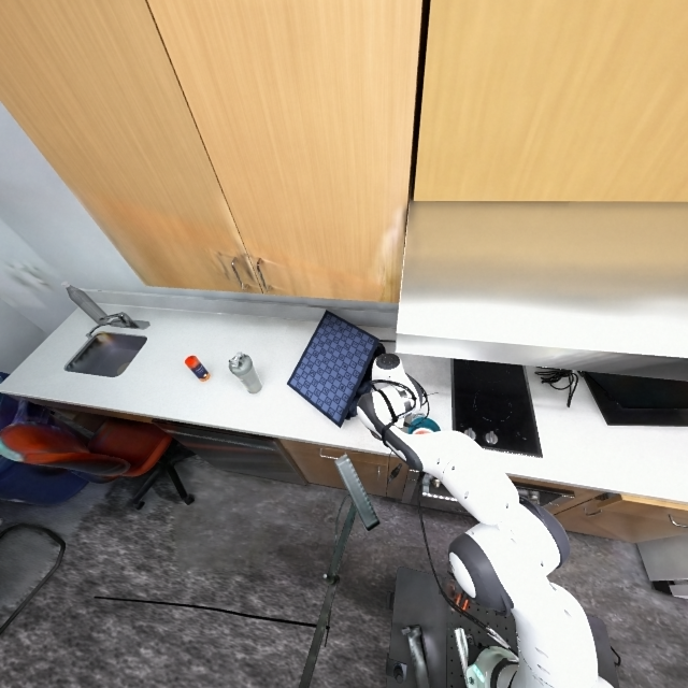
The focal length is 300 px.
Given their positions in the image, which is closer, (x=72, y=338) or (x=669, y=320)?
(x=669, y=320)

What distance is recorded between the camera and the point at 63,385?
1461mm

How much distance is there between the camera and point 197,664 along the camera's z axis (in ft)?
4.753

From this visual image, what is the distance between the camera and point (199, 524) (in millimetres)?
1826

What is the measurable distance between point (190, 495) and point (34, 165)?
1.804 meters

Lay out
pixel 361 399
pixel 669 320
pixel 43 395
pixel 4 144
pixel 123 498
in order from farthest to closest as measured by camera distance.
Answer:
pixel 123 498 → pixel 43 395 → pixel 4 144 → pixel 361 399 → pixel 669 320

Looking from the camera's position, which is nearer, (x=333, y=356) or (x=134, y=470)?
(x=333, y=356)

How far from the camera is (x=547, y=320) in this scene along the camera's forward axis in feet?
1.959

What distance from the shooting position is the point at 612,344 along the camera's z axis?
57.4 cm

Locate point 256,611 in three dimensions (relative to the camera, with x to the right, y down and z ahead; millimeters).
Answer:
(-448, 1365, 1551)

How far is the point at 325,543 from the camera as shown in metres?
1.706

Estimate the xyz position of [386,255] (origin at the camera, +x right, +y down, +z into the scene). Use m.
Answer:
(0.109, -0.228, 0.780)

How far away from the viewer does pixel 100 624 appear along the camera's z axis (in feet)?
5.173

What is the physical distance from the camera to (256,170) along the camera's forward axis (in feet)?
2.208

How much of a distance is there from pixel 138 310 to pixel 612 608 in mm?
2874

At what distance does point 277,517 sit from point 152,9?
2057 millimetres

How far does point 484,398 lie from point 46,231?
84.22 inches

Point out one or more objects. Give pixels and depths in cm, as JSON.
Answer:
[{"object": "blue checkered panel", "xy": [321, 385], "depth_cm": 127.6}, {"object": "orange chair", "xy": [124, 438], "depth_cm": 163.4}]
